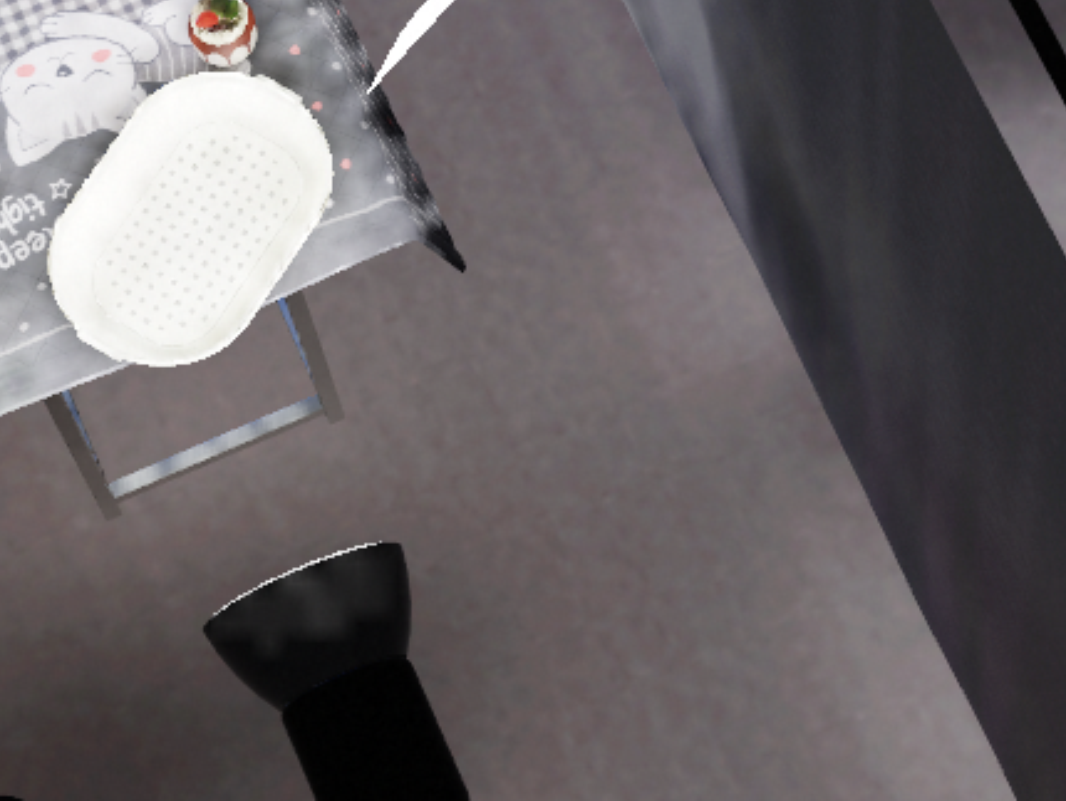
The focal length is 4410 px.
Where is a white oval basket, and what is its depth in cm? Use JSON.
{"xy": [127, 251], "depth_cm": 436.5}
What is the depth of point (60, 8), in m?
4.483
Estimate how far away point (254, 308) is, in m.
4.274
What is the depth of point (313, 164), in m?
4.360
